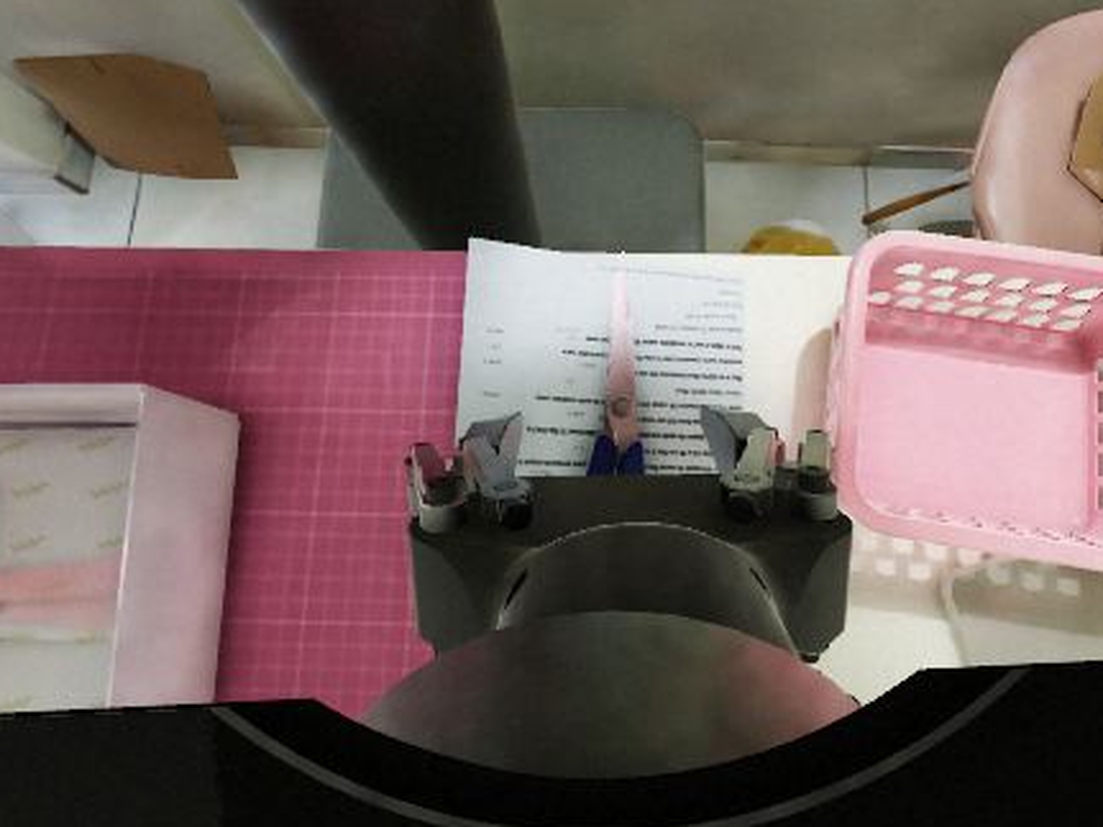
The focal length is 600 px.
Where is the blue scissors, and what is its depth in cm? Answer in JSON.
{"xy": [625, 390], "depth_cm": 29.7}
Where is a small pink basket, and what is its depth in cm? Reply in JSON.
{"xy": [943, 393], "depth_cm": 30.4}
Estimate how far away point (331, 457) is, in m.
0.302
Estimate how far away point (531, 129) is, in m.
0.888
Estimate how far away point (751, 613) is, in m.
0.081
